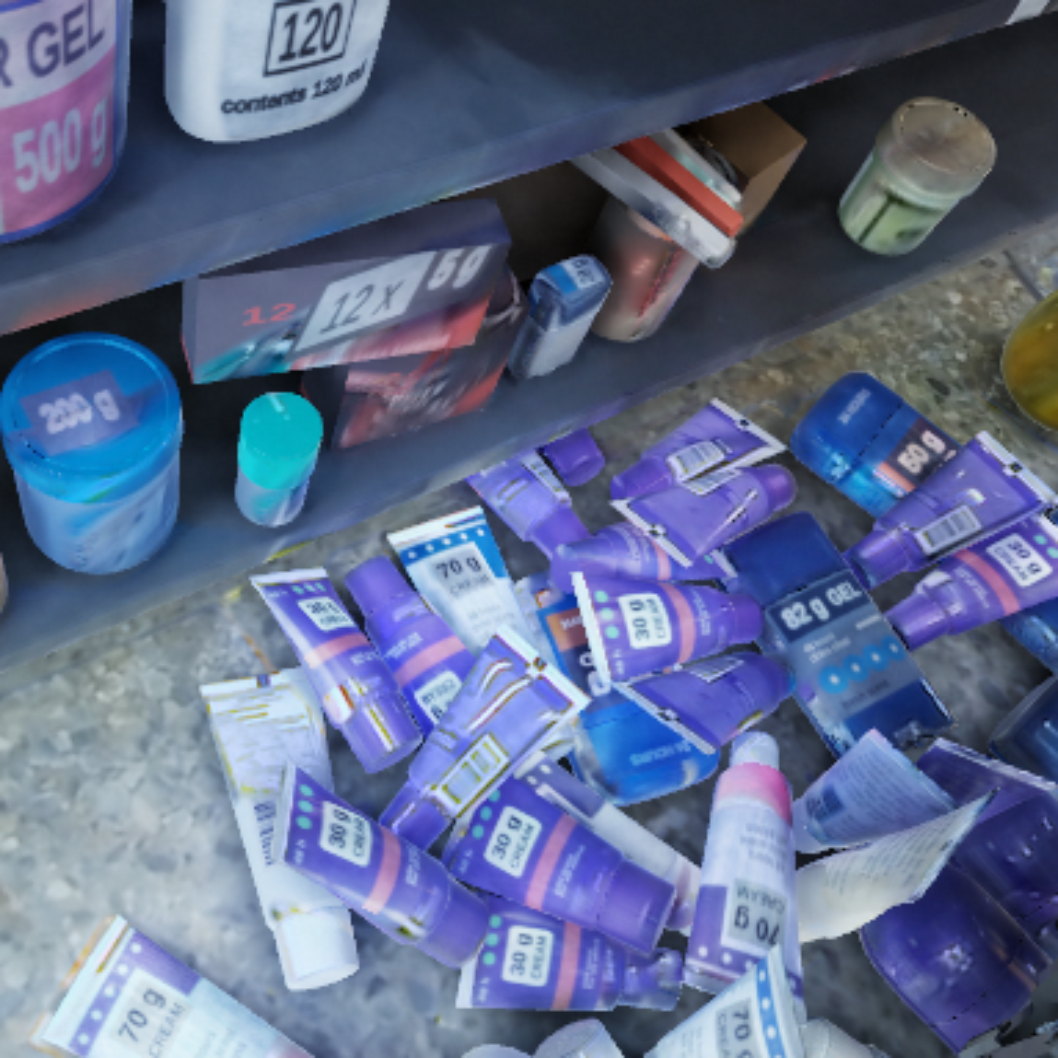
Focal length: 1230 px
How wide does the purple tube at [973, 493] measure?
A: 39 millimeters
B: 81 millimeters
A: 39 millimeters
How long is the purple tube at [973, 493], as best you can tell?
A: 98 millimeters
B: 339 millimeters
C: 182 millimeters
A: 98 millimeters
The purple tube at [973, 493] vs the tub at [139, 526], which is nearer the lens?
A: the tub
B: the purple tube
A: the tub
How far from the white bottle at [266, 26] is the purple tube at [973, 493]?
A: 437 millimeters
B: 229 millimeters
C: 835 millimeters
D: 1594 millimeters
A: 437 millimeters
what depth is the white bottle at [266, 26] at
A: 291 millimeters
B: 472 millimeters
A: 291 millimeters
